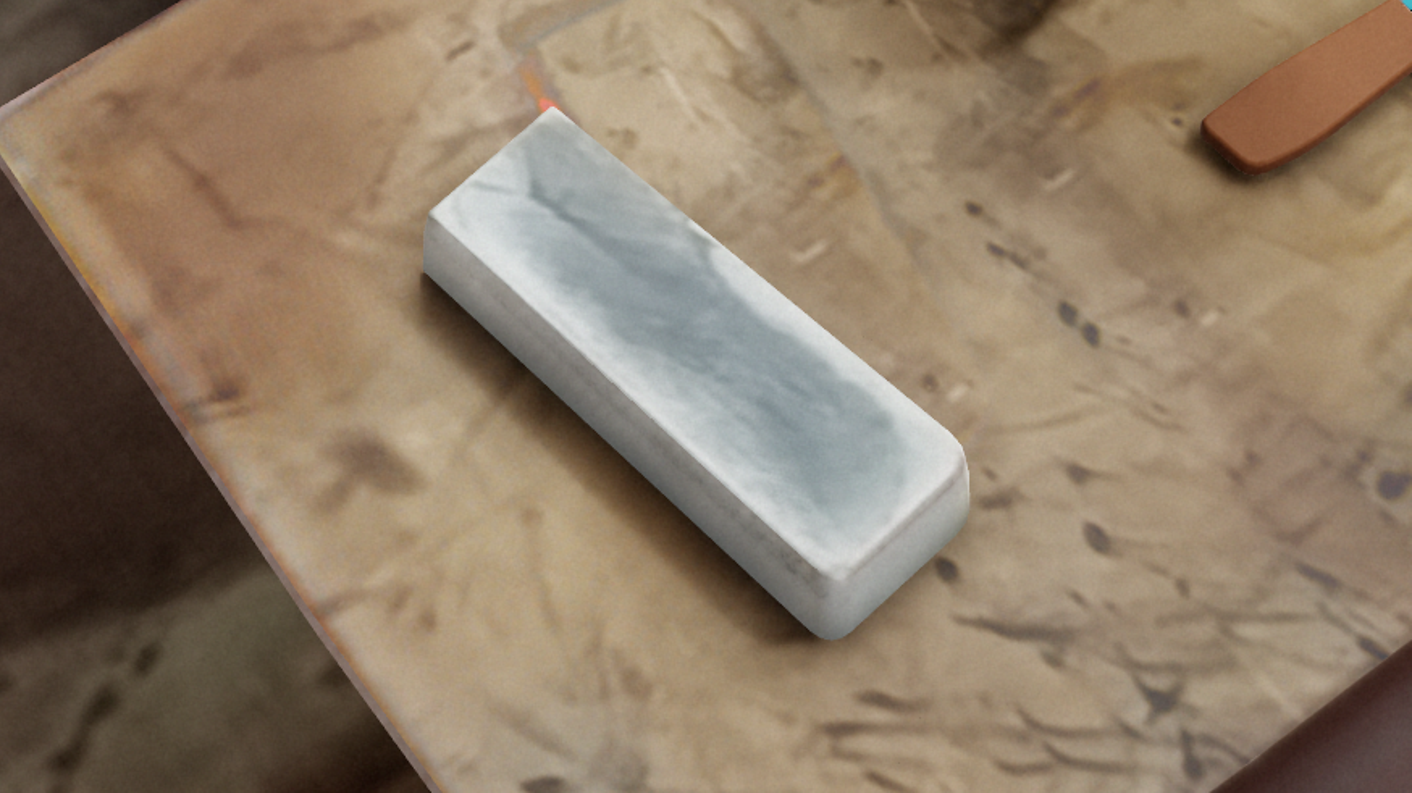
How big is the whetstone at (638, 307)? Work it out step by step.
Physical size ≈ 18.6 cm
Opposite edges: (484, 164), (918, 568)
Apparent size = sqrt((918 - 484)^2 + (568 - 164)^2) = 593 px
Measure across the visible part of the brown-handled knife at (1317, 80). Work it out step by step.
Physical size ≈ 2.8 cm
Opposite edges: (1299, 53), (1346, 124)
Apparent size = sqrt((1346 - 1299)^2 + (124 - 53)^2) = 85 px
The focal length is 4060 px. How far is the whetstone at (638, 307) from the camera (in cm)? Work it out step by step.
Depth = focal length * physical size / apparent size = 4060 * 18.6 / 593 = 127.3 cm
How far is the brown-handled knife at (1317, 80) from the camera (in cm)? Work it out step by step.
Depth = focal length * physical size / apparent size = 4060 * 2.8 / 85 = 133.7 cm
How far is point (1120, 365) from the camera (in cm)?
126.5
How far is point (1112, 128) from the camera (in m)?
1.306
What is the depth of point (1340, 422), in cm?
125.3
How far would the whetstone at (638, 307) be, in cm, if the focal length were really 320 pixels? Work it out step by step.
Depth = focal length * physical size / apparent size = 320 * 18.6 / 593 = 10.0 cm
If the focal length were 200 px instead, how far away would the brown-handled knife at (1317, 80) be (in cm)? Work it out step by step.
Depth = focal length * physical size / apparent size = 200 * 2.8 / 85 = 6.6 cm
